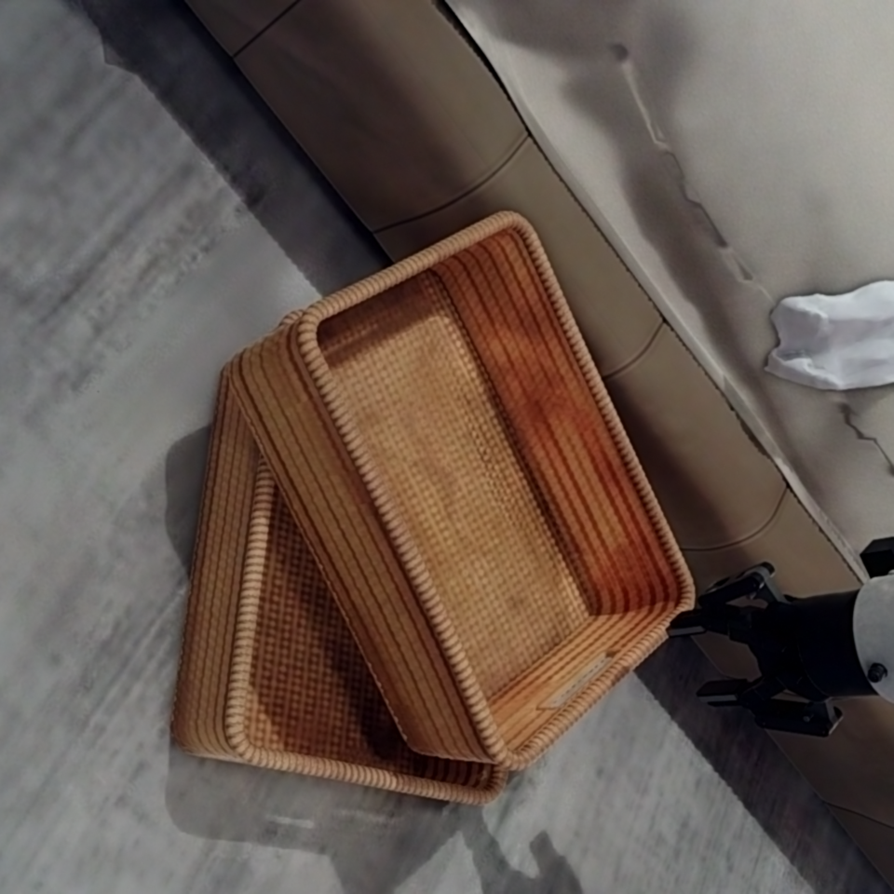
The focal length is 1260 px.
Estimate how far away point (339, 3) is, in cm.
108.2
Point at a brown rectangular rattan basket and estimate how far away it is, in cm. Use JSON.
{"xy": [516, 484], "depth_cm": 121.0}
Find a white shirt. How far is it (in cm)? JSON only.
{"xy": [834, 334], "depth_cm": 115.1}
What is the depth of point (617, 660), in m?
1.076
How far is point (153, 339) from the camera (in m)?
1.167
